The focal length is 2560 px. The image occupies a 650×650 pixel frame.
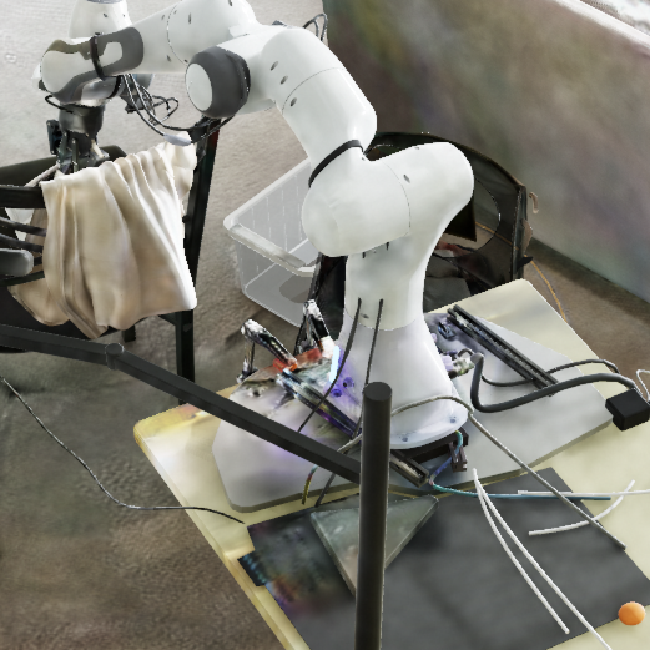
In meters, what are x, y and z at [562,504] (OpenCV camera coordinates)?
(0.335, 0.254, 3.609)

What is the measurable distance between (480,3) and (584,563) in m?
1.396

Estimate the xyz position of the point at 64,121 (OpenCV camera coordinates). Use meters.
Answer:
(-0.420, -0.327, 4.124)

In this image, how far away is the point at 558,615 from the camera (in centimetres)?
345.5

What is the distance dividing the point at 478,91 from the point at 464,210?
0.288 metres

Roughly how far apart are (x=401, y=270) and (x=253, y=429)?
50.6 cm

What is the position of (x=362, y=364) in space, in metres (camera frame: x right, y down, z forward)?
(0.053, 0.057, 3.623)

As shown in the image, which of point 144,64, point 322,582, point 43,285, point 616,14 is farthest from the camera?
point 616,14

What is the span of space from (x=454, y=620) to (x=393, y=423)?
0.320 metres

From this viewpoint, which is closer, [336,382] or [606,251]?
[336,382]

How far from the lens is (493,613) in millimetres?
3457

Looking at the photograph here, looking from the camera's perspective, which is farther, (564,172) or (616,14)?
(564,172)

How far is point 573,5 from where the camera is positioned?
14.478 ft

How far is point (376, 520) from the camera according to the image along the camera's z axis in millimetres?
3083

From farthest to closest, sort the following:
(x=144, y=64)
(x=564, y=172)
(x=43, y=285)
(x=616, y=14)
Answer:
(x=564, y=172) → (x=616, y=14) → (x=43, y=285) → (x=144, y=64)

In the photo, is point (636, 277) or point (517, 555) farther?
point (636, 277)

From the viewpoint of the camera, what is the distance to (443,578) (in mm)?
3503

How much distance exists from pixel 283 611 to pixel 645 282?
1579 millimetres

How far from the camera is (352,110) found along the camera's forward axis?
3510 mm

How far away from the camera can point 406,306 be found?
357.6 cm

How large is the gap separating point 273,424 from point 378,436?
179 millimetres

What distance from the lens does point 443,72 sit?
4.820 meters

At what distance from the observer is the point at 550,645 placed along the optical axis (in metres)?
3.416
